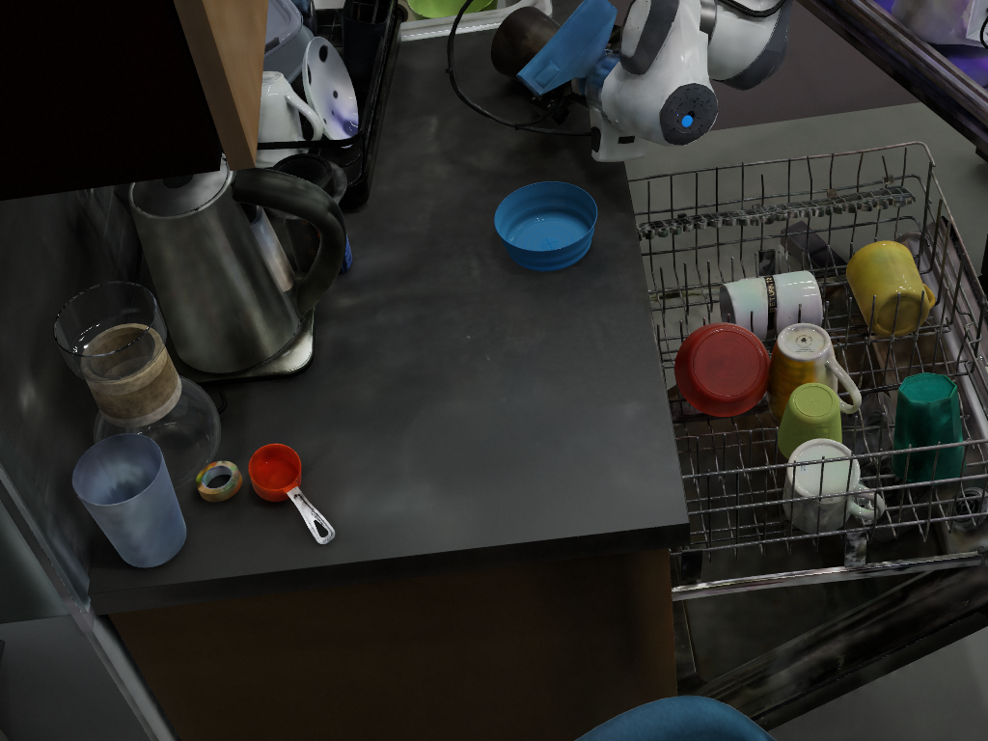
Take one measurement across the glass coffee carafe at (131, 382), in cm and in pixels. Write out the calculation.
Real span ≈ 22.4 cm
Opposite edges: (80, 292), (188, 483)
Apparent span = √((188 - 80)² + (483 - 292)²) = 219 px
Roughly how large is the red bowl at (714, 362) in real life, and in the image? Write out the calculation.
Real span ≈ 11.7 cm
Opposite edges: (722, 322), (722, 416)
Apparent span = 416 - 322 = 94 px
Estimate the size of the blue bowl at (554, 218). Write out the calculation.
Real span ≈ 11.6 cm
Opposite edges: (495, 226), (594, 226)
Apparent span = 594 - 495 = 99 px
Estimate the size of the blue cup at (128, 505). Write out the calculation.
Real span ≈ 13.7 cm
Opposite edges: (106, 438), (149, 567)
Apparent span = √((149 - 106)² + (567 - 438)²) = 136 px
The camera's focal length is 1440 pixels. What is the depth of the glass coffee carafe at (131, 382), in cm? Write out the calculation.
Depth = focal length × real span / apparent span = 1440 × 22.4 / 219 = 147.3 cm
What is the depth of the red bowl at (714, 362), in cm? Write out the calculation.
Depth = focal length × real span / apparent span = 1440 × 11.7 / 94 = 179.2 cm
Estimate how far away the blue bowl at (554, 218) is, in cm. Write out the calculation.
Depth = focal length × real span / apparent span = 1440 × 11.6 / 99 = 168.7 cm
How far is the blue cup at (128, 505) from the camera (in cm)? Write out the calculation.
Depth = focal length × real span / apparent span = 1440 × 13.7 / 136 = 145.1 cm
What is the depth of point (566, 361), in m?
1.576
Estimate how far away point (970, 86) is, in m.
1.930
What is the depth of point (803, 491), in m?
1.632
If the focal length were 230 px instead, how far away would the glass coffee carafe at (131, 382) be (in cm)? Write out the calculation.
Depth = focal length × real span / apparent span = 230 × 22.4 / 219 = 23.5 cm
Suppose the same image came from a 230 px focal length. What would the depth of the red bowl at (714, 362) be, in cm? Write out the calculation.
Depth = focal length × real span / apparent span = 230 × 11.7 / 94 = 28.6 cm
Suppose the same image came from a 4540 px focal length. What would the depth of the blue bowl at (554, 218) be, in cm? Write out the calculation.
Depth = focal length × real span / apparent span = 4540 × 11.6 / 99 = 532.0 cm
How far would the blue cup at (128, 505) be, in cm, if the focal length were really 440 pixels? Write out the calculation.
Depth = focal length × real span / apparent span = 440 × 13.7 / 136 = 44.3 cm
